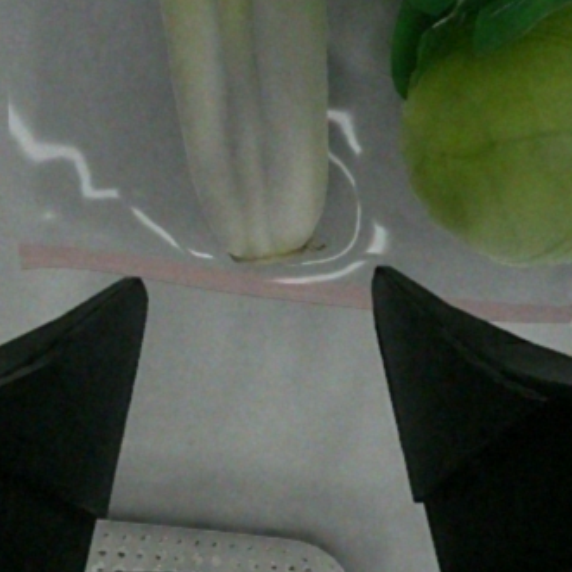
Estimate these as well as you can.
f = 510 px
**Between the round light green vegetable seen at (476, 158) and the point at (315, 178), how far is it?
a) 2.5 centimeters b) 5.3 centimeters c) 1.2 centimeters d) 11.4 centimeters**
b) 5.3 centimeters

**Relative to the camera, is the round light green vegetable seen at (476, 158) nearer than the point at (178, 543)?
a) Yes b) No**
a) Yes

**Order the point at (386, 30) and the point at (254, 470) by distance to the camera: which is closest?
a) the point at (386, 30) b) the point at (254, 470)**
a) the point at (386, 30)

